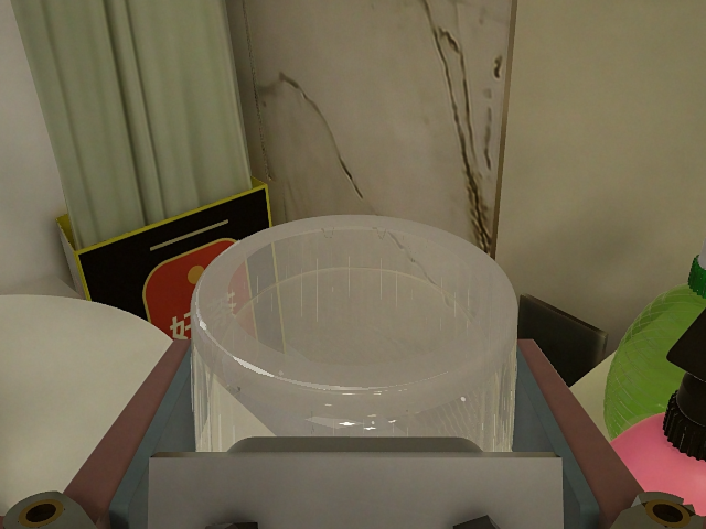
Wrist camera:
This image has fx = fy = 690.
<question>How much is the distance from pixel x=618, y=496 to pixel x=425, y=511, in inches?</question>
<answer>3.1 in</answer>
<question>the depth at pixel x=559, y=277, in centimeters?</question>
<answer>64.2 cm</answer>
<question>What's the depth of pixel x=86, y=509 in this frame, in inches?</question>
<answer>4.2 in</answer>
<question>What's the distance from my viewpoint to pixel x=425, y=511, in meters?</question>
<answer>0.045 m</answer>
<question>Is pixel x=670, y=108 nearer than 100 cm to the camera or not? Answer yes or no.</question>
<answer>yes</answer>
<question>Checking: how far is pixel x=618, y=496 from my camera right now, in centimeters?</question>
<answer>11.0 cm</answer>
